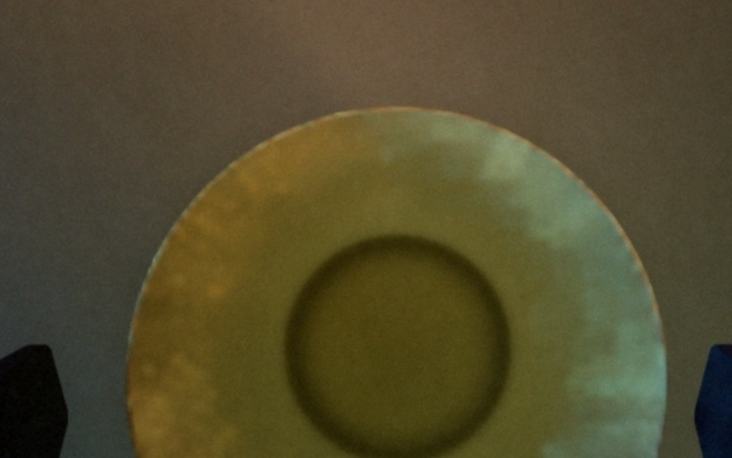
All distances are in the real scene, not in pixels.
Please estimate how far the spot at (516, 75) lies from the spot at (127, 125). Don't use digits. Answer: Ninety-seven millimetres
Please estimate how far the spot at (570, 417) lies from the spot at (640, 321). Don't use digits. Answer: Thirty-two millimetres
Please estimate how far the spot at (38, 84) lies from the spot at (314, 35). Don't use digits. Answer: Seventy millimetres
